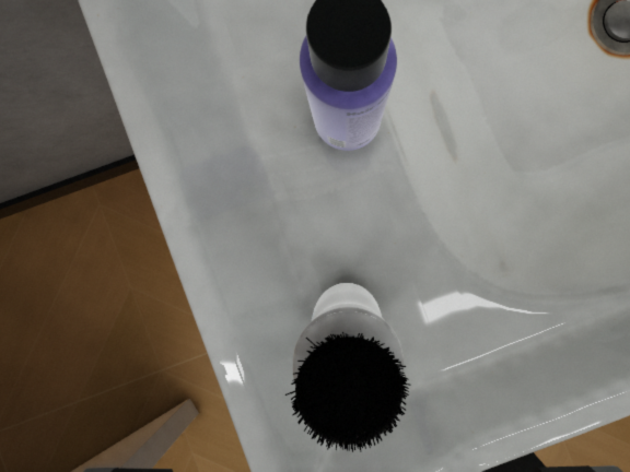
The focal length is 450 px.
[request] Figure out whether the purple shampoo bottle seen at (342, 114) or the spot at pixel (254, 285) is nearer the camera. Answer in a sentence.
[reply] That's the purple shampoo bottle seen at (342, 114).
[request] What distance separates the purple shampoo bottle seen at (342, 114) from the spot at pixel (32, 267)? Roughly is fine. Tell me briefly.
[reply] About 108 cm apart.
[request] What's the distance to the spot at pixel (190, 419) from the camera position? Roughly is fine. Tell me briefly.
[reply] Around 98 cm.
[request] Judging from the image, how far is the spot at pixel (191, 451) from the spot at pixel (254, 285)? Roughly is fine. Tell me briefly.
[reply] Looks like 93 cm.
